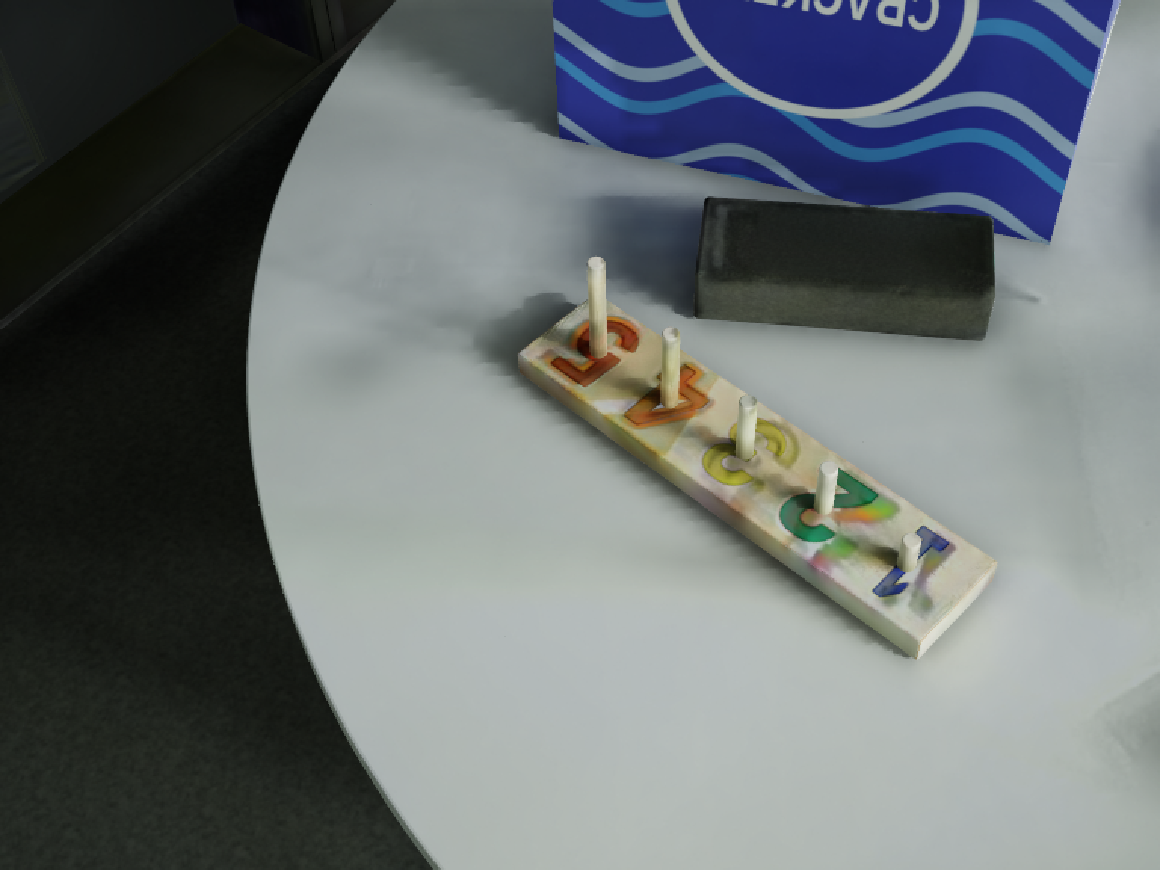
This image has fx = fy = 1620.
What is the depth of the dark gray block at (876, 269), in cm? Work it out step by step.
True size ≈ 12.6 cm
Edge pixels: (697, 256), (995, 279)
Size in the image = √((995 - 697)² + (279 - 256)²) = 299 px
Depth = focal length · true size / size in the image = 1620 · 12.6 / 299 = 68.3 cm
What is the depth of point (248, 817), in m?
1.74
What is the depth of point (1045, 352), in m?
0.70
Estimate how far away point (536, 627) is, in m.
0.62
